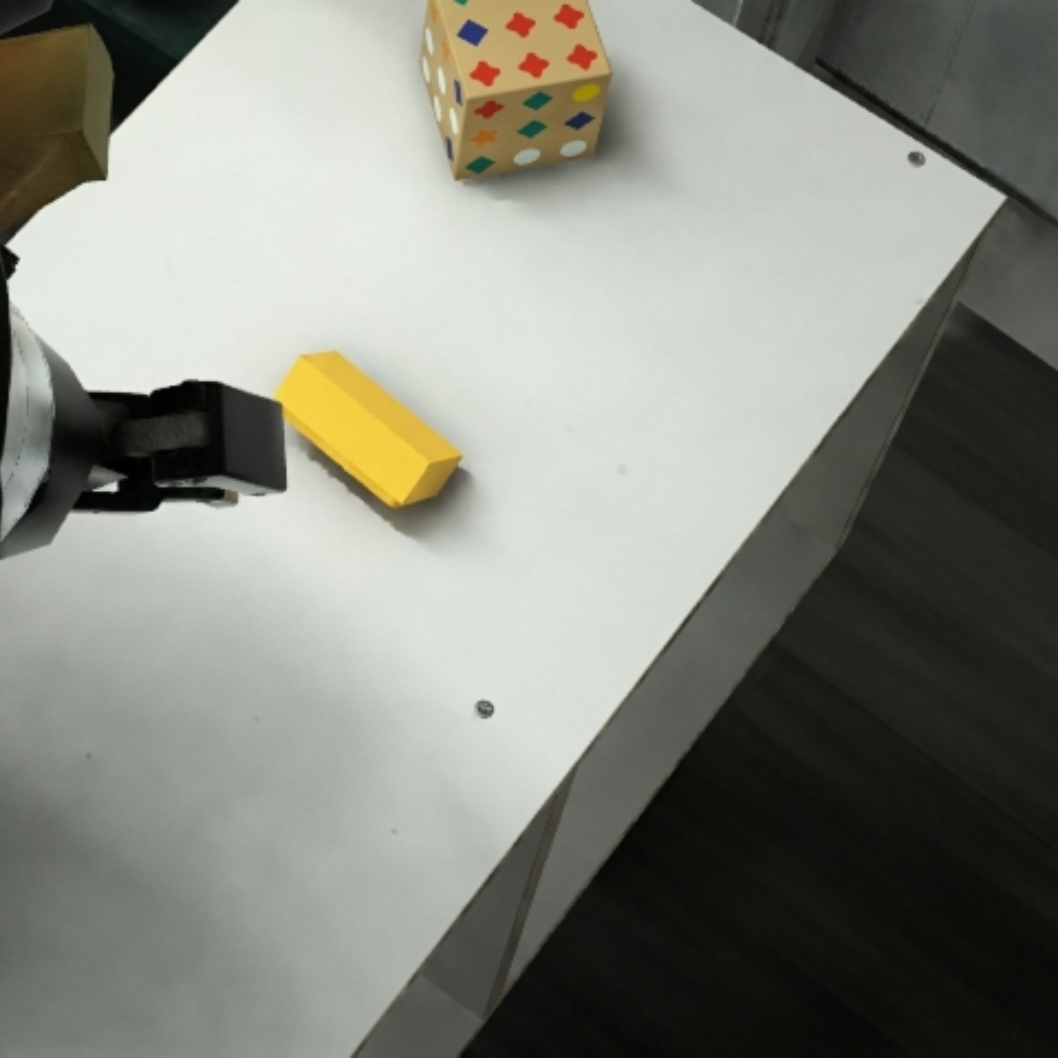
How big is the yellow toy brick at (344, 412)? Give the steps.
True size ≈ 7.0 cm
Endpoints: (291, 369), (438, 490)
Size in the image = sqrt((438 - 291)^2 + (490 - 369)^2) = 190 px
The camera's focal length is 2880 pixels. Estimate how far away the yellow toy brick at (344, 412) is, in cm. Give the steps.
Distance from the camera = focal length * true size / size in the image = 2880 * 7.0 / 190 = 106.1 cm
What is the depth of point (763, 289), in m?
1.116
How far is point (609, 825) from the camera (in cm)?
133.6
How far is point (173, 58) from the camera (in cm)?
192.7
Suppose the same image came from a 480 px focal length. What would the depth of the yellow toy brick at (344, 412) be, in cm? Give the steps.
Distance from the camera = focal length * true size / size in the image = 480 * 7.0 / 190 = 17.7 cm
